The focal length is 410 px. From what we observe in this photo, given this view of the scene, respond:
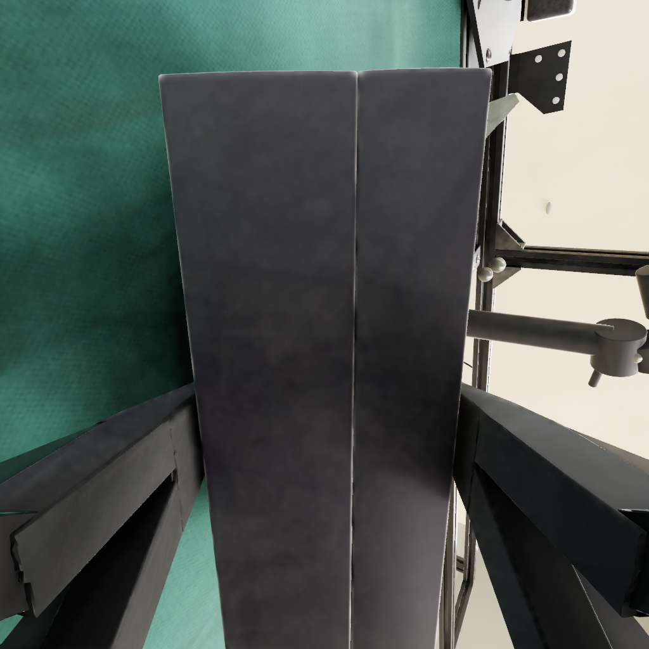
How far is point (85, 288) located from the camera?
4.16 inches

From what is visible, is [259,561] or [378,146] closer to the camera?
[378,146]

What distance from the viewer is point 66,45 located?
94 millimetres

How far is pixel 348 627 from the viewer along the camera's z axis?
3.82 inches

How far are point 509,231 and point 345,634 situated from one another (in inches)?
17.85

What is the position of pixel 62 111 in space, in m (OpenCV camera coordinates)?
(-0.060, -0.049, 0.095)

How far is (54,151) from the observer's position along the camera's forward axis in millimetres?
95

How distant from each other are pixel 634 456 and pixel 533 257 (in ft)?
1.46

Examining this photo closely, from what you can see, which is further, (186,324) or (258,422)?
(186,324)

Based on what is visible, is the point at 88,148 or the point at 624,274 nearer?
the point at 88,148

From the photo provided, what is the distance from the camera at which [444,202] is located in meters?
0.07

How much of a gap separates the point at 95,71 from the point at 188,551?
0.15 m

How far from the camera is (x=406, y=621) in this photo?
0.314ft

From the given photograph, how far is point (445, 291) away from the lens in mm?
72

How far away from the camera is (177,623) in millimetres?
153

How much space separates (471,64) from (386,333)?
377mm

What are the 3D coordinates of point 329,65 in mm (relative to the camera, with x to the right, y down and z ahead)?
(2, -112, 180)
